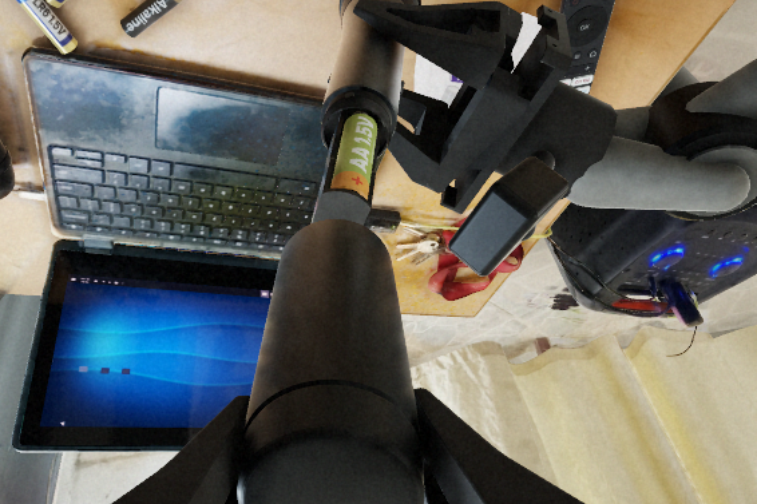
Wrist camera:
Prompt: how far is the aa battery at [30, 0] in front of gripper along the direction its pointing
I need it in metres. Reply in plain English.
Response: Close to 0.315 m.

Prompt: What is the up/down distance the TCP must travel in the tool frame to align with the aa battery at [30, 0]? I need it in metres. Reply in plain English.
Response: I'd say 0.084 m up.

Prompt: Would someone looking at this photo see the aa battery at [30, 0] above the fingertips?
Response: Yes.

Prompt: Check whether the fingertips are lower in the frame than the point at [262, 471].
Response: No.

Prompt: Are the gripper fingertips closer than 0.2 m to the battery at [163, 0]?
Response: No.

